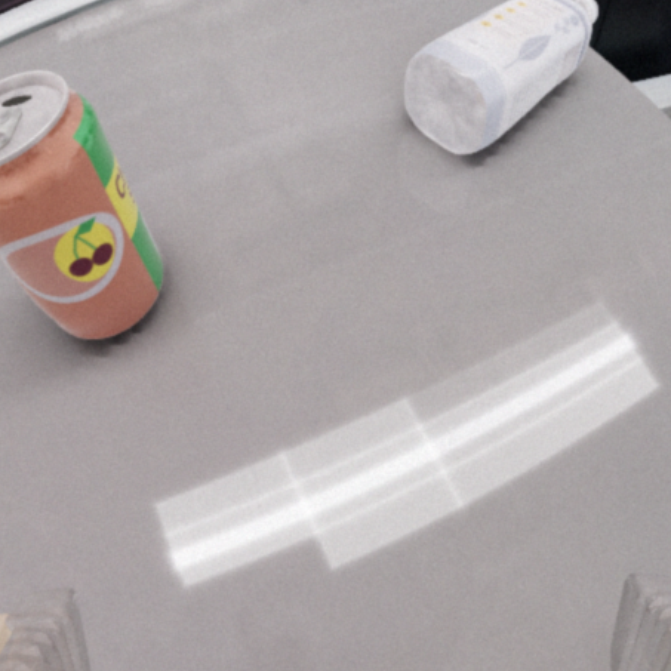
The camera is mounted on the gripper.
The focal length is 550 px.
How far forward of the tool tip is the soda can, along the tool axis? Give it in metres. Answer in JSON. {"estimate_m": 0.098}
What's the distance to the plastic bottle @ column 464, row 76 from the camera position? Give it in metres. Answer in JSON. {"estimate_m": 0.260}
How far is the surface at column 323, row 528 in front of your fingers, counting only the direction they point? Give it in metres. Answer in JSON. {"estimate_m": 0.107}
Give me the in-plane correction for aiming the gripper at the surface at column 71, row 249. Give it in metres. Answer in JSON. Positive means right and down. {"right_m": -0.100, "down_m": -0.082}
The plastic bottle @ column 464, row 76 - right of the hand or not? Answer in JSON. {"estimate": true}
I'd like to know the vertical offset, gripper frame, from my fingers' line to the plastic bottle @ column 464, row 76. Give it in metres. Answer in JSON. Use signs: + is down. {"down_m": -0.175}
